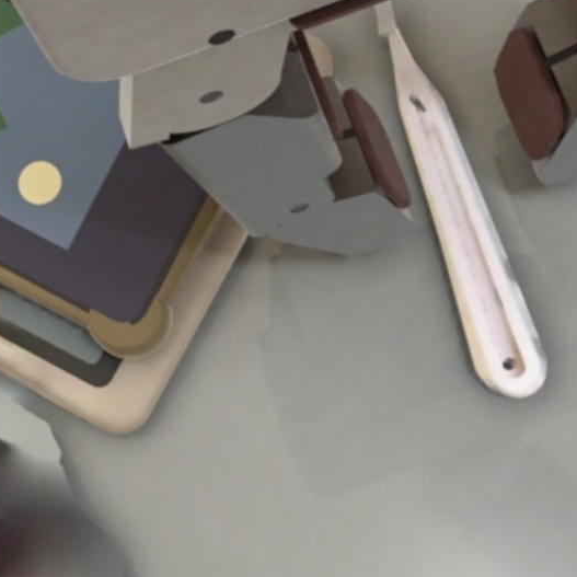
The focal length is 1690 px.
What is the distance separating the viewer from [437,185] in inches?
18.39

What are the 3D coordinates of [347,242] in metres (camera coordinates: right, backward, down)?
(0.015, -0.442, -0.012)

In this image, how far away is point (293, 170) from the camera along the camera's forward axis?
375 millimetres

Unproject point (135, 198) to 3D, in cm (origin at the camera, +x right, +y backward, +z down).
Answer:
(-4.2, -45.7, -2.4)

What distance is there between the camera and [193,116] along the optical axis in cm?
32.9

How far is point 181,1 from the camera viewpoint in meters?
0.278

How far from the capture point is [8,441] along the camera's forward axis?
1.493 feet

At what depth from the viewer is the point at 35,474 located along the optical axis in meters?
0.450

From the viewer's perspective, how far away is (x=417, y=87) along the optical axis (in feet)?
1.564

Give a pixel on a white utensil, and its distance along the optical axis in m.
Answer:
(477,288), 0.459 m

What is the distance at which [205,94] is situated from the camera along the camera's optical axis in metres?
0.322
